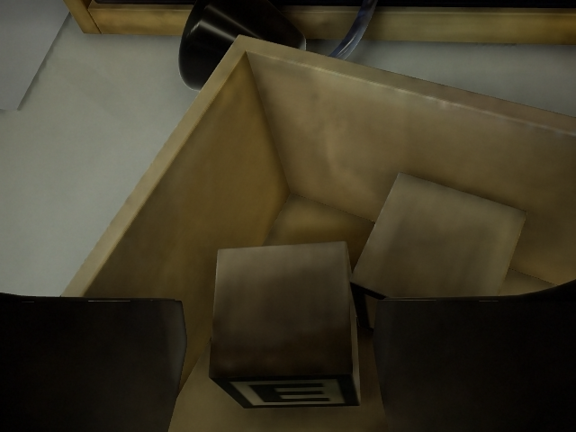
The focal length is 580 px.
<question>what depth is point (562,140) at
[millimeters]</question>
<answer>101 mm, roughly.</answer>
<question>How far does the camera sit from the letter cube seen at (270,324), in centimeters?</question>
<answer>It's about 11.9 cm away.</answer>
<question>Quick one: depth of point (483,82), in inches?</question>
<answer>Approximately 7.2 in.</answer>
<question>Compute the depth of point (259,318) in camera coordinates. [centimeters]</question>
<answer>12.0 cm from the camera.</answer>
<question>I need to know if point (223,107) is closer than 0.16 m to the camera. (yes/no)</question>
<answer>Yes</answer>
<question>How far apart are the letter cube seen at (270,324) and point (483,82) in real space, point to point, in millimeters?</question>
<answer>Best guess: 113 mm.</answer>
